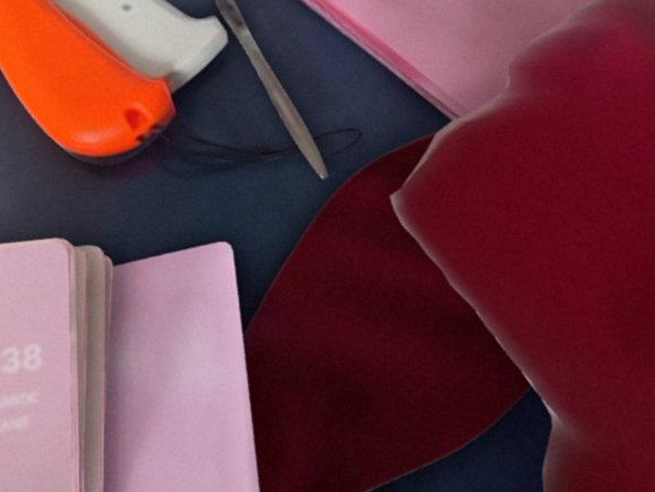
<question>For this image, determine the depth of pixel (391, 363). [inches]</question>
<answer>Maybe 8.2 inches.</answer>
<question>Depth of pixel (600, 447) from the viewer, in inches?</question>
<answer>That's 5.6 inches.</answer>
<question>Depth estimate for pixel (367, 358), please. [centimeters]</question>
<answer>Approximately 20.7 centimeters.</answer>
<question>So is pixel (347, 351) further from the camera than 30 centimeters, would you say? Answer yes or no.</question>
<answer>No.</answer>
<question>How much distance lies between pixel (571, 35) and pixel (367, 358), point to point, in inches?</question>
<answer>Estimated: 4.6 inches.</answer>
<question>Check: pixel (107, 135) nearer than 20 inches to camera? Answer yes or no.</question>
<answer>Yes.</answer>
